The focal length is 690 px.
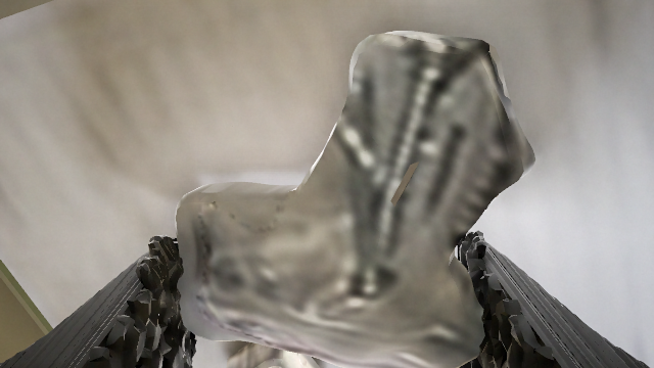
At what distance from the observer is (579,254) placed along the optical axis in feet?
0.42

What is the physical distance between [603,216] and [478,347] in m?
0.04

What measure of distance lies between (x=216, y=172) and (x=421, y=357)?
0.05 m

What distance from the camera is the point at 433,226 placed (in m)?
0.09

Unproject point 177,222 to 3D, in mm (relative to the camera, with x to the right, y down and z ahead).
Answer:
(-22, 6, 100)

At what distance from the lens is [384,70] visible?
78 mm

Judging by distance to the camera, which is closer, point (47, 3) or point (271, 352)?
point (47, 3)

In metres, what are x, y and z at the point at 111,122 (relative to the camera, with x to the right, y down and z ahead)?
(-0.035, -0.010, 0.112)

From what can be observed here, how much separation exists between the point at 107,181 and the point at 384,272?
0.184 feet

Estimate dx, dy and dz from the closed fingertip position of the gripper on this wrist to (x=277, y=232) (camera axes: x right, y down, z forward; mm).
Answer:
(-6, -7, -17)

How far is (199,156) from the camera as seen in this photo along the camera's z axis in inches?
4.56

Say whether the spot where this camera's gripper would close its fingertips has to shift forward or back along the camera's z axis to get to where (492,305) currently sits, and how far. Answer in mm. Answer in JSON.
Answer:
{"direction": "back", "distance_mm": 23}

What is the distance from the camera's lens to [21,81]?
108 millimetres

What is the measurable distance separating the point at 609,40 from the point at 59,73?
84 mm

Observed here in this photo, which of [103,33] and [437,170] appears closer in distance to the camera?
[437,170]

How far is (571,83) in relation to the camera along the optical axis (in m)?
0.11

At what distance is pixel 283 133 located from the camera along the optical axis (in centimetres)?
11.3

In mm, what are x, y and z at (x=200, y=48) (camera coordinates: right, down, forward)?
(-19, -21, 105)

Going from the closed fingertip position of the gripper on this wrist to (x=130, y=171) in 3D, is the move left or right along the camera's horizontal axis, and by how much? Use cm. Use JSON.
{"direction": "left", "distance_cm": 3.3}

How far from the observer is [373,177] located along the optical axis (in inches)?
3.33

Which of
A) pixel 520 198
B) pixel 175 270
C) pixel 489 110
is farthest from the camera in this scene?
pixel 520 198

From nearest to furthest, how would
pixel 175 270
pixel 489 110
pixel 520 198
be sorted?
pixel 489 110 → pixel 175 270 → pixel 520 198

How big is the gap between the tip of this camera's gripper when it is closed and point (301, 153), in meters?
0.02

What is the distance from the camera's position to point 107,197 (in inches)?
4.75

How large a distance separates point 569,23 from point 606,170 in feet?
0.09

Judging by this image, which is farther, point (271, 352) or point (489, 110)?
point (271, 352)

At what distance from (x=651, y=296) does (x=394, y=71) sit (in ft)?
0.28
